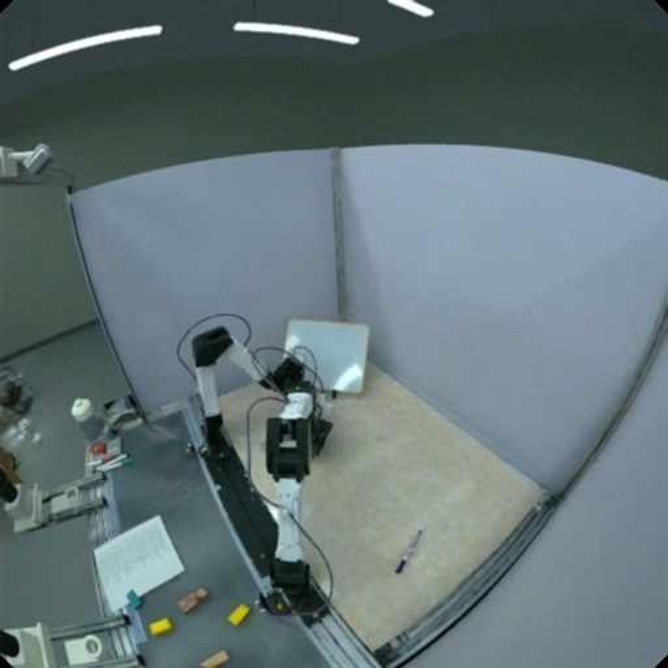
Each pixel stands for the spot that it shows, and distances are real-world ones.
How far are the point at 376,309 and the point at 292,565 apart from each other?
1.03m

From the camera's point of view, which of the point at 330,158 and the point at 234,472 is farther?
the point at 330,158

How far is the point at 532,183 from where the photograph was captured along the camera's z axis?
61.1 cm

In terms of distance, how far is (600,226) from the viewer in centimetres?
50.3

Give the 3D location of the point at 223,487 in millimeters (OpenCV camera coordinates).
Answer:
(-350, 487, 892)

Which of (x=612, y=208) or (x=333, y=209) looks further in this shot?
(x=333, y=209)

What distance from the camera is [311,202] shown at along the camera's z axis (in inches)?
48.55

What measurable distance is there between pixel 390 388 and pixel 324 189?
872mm

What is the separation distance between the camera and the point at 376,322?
137.9 centimetres

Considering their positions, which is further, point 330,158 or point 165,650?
point 330,158

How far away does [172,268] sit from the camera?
1032 mm

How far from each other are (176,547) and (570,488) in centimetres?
117.2

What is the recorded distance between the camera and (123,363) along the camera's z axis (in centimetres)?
104.7

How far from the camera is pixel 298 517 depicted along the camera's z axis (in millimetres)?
591

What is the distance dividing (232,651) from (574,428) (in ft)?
3.47

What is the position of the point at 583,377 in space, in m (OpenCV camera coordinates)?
(0.645, 0.113, 0.642)

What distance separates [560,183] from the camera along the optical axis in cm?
55.0
